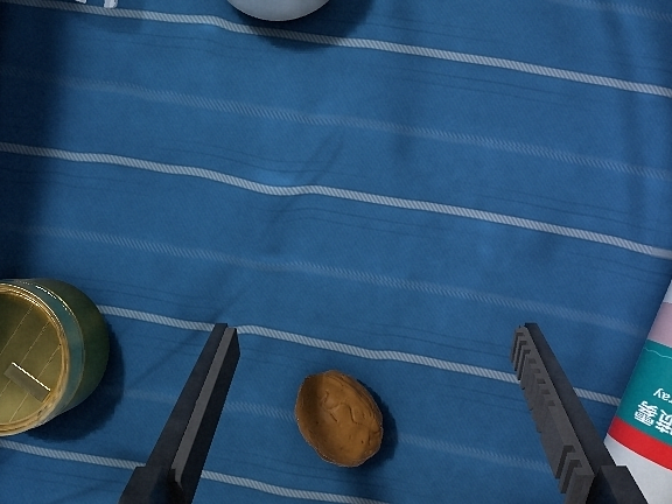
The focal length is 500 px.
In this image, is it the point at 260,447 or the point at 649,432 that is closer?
the point at 649,432

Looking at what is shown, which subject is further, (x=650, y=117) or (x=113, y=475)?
(x=113, y=475)

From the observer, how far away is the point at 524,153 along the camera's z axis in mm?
220

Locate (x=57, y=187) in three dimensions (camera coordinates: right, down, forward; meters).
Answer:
(-0.130, -0.030, 0.243)

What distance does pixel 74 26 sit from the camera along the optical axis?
9.52 inches

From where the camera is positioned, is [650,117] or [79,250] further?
[79,250]

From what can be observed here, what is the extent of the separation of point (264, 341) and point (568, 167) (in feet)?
0.52

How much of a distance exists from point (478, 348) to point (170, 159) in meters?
0.17

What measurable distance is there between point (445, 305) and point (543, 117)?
9.5 cm

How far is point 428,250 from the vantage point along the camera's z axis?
225 mm

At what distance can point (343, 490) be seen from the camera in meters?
0.23

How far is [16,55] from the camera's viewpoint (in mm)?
244

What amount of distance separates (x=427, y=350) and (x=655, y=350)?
92 millimetres

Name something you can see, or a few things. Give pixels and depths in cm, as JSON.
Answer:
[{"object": "gold round tin", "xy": [72, 299], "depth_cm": 23.0}, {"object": "brown walnut", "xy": [328, 394], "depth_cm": 20.2}]

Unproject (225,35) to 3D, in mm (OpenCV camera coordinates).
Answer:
(-50, -100, 234)

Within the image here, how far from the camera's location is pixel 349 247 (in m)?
0.23

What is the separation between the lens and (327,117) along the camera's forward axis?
230 mm

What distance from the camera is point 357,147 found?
22.8cm
